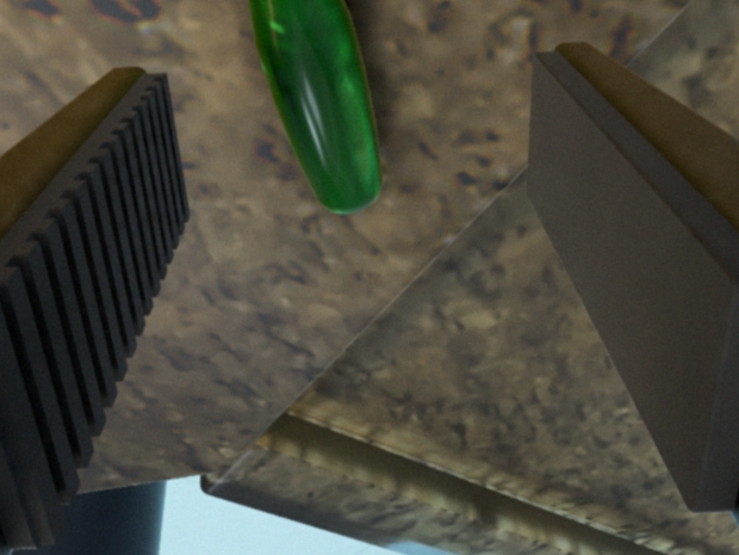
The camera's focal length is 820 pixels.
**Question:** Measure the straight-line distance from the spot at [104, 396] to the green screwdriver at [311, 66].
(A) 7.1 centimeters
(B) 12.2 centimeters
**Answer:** (B)

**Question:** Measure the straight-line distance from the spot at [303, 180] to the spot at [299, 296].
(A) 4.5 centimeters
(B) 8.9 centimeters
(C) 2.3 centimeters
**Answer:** (A)

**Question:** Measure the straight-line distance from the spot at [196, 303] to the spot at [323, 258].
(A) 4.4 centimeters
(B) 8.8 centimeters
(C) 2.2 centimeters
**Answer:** (A)

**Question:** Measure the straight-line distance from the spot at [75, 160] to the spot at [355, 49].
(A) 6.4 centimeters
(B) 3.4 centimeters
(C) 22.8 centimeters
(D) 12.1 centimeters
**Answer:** (D)

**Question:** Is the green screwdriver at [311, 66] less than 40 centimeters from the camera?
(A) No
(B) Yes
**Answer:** (B)

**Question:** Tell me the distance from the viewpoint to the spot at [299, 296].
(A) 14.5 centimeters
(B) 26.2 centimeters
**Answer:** (B)

